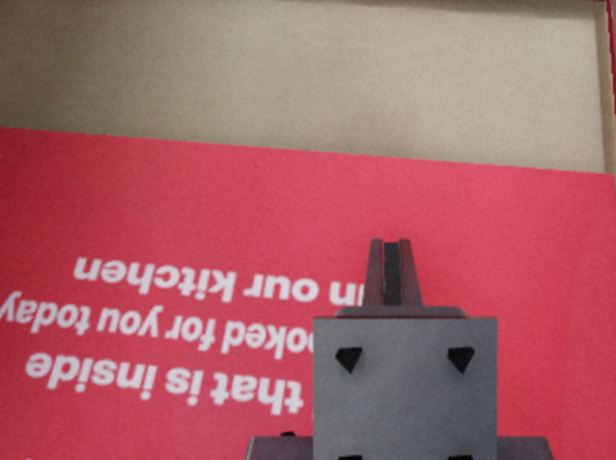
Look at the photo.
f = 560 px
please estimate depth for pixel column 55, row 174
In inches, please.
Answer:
9.5 inches.
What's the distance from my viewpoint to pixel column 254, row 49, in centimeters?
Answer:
Maybe 27.1 centimeters.
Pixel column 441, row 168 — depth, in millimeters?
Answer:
Depth: 222 millimeters.
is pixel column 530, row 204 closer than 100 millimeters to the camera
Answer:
No
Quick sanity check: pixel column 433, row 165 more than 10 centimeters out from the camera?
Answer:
Yes
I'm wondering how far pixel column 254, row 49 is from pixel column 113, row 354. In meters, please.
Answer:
About 0.150 meters apart.
